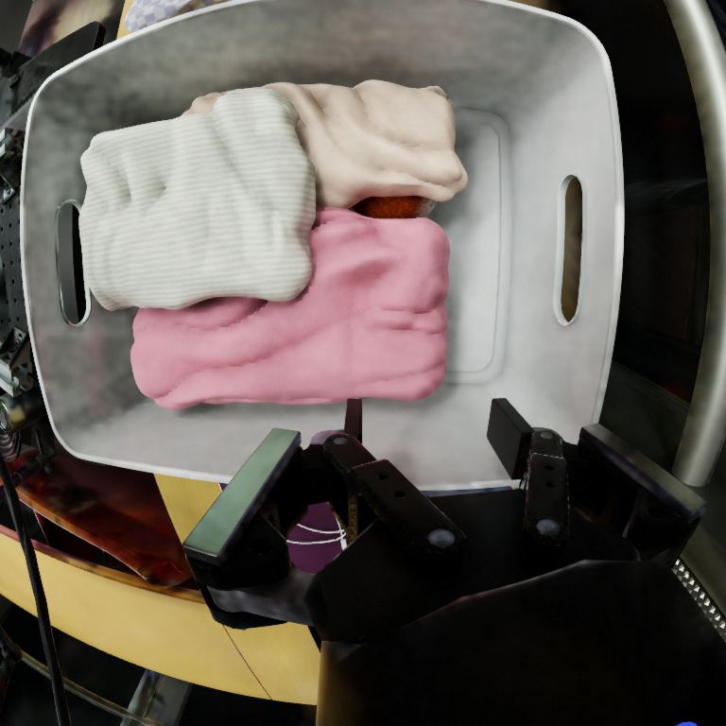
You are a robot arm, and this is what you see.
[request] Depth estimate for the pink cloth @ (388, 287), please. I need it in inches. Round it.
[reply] 9
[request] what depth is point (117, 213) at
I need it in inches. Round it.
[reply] 8
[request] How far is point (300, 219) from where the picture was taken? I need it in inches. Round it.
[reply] 8
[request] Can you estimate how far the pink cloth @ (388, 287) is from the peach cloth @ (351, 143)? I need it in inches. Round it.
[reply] 4
